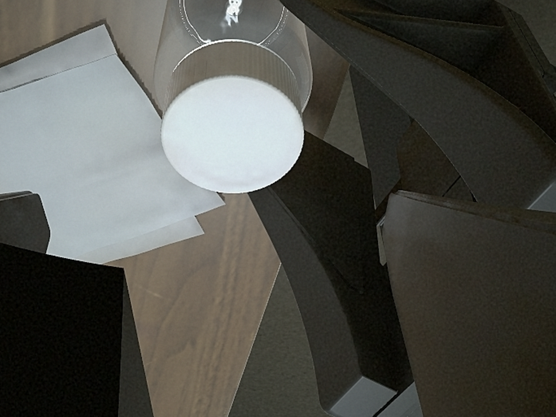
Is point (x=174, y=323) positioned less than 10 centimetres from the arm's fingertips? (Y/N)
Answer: N
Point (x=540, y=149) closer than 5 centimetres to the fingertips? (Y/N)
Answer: N
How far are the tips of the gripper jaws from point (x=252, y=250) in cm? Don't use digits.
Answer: nineteen centimetres
